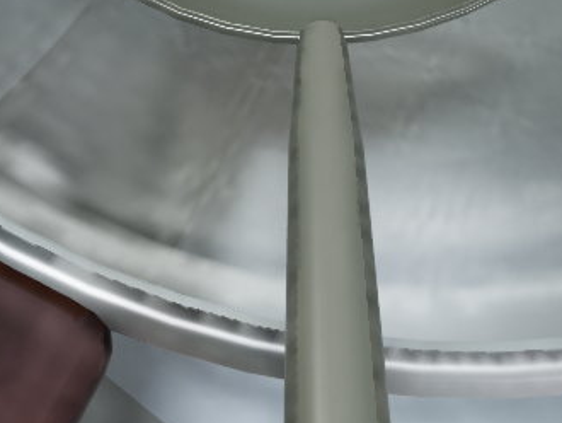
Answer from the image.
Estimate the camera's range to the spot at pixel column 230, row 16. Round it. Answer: about 15 cm
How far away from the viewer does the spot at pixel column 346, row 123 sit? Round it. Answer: about 13 cm
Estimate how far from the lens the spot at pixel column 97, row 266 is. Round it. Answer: about 12 cm
